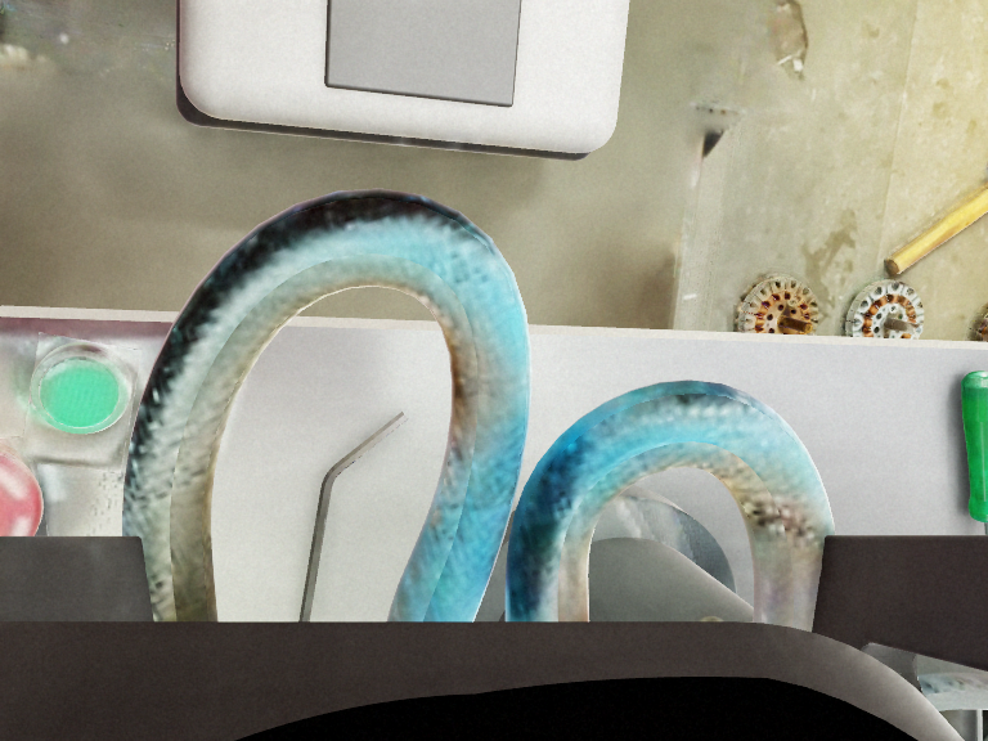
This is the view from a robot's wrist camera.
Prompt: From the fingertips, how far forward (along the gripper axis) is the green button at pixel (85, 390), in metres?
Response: 0.176 m or so.

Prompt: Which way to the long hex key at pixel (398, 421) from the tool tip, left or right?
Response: Left!

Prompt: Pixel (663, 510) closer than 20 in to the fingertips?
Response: yes

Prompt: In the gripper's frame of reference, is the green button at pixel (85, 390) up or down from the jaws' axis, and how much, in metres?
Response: It's 0.013 m down.

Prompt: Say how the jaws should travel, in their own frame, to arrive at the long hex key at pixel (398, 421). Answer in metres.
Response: Shift 0.034 m left, 0.032 m down and 0.215 m forward.

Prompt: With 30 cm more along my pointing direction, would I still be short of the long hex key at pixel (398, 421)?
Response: no

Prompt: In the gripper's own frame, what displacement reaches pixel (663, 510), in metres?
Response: The TCP reaches pixel (663, 510) after a tool-frame translation of 0.067 m right, 0.072 m down and 0.231 m forward.

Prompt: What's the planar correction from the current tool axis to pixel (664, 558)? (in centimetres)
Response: The in-plane displacement from the gripper axis to pixel (664, 558) amounts to 6.3 cm right and 8.1 cm down.

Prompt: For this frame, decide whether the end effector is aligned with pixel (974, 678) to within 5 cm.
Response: no

